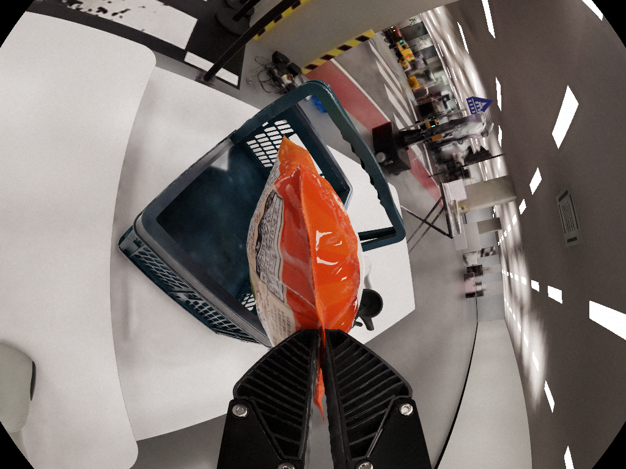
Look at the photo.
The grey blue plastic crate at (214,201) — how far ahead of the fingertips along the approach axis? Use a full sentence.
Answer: The remaining forward travel before the fingers are even with the grey blue plastic crate at (214,201) is 29.5 cm.
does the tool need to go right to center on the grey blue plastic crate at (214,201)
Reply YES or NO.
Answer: NO
